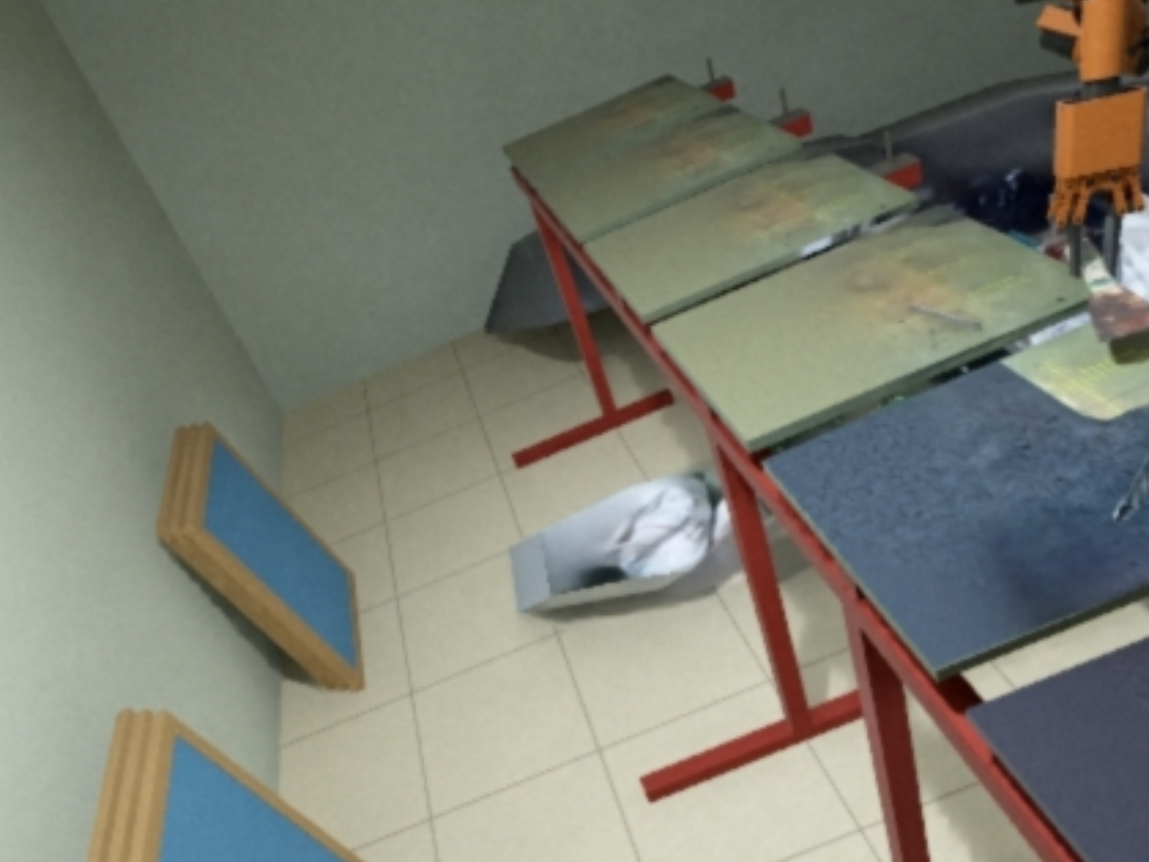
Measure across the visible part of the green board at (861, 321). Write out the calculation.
Physical span ≈ 51.8 cm
Opposite edges: (697, 390), (1034, 249)
Apparent span = √((1034 - 697)² + (390 - 249)²) = 365 px
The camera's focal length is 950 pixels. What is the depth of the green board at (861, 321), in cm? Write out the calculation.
Distance from the camera = focal length × physical span / apparent span = 950 × 51.8 / 365 = 134.8 cm
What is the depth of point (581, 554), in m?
2.266
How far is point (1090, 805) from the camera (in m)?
0.742
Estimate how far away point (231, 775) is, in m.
1.694
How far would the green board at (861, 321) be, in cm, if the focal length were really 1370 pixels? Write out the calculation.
Distance from the camera = focal length × physical span / apparent span = 1370 × 51.8 / 365 = 194.4 cm
